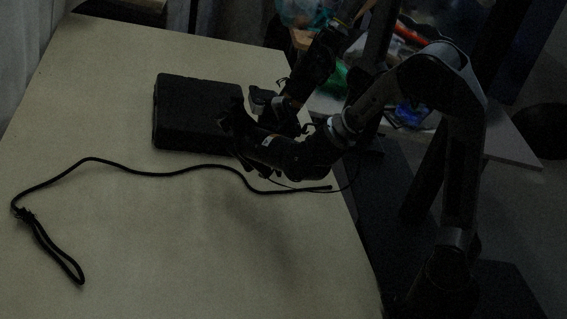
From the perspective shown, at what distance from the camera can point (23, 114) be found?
1171 mm

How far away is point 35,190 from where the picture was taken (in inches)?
38.73

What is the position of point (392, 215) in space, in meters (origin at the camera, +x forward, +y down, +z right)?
(1.179, 0.119, 0.231)

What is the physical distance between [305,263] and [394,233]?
0.731ft

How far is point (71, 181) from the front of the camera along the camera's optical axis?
1028mm

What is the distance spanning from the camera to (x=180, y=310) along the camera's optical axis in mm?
844

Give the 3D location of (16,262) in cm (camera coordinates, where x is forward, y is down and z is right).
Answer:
(84.0, 15.5, -40.3)

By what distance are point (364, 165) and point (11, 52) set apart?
79.9 cm

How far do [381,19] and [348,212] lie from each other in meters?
0.428

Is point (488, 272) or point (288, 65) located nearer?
point (488, 272)

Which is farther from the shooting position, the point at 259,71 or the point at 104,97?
the point at 259,71

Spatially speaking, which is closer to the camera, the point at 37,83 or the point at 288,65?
the point at 37,83

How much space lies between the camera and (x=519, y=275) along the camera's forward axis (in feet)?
4.993

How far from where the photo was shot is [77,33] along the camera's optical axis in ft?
5.160

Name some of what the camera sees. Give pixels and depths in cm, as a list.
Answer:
- black cord (26,217): 89.3 cm

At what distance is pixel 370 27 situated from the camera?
49.15 inches

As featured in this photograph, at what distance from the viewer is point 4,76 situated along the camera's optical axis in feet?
3.555

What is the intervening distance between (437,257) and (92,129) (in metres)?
0.771
